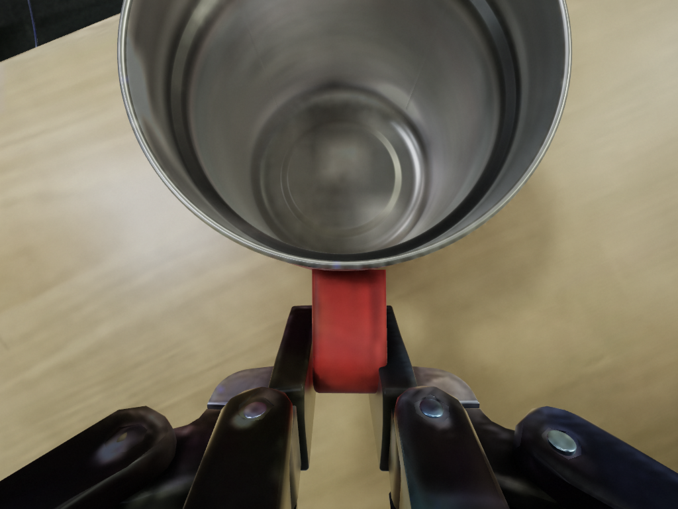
1. Not the pixel distance, the real one: how far is the surface at (549,213) from the surface at (359,318)? Give it in inches.
Approximately 5.1 inches
2. Is the surface at (240,221) further back in the scene than the surface at (549,213)? Write 1 for yes and 0 for no.
0
3. Measure the straight-line distance from the surface at (639,55) to the surface at (275,502). Give it in inches.
Approximately 9.1 inches
